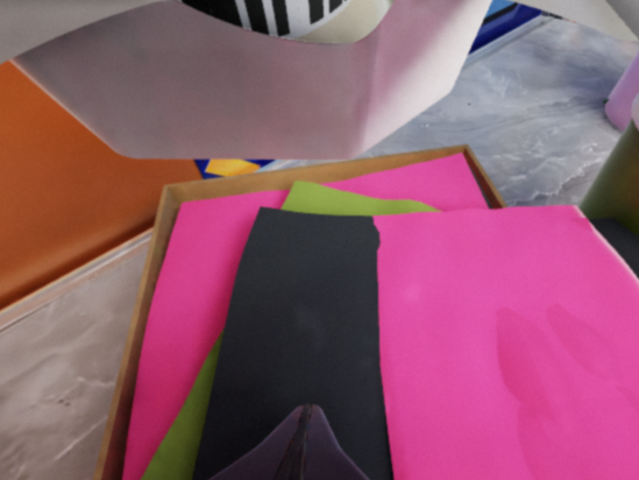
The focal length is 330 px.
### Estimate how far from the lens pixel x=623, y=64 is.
14.3 in

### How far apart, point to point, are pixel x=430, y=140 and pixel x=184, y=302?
10.1 in

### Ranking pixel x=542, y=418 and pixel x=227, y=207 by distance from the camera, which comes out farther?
pixel x=227, y=207

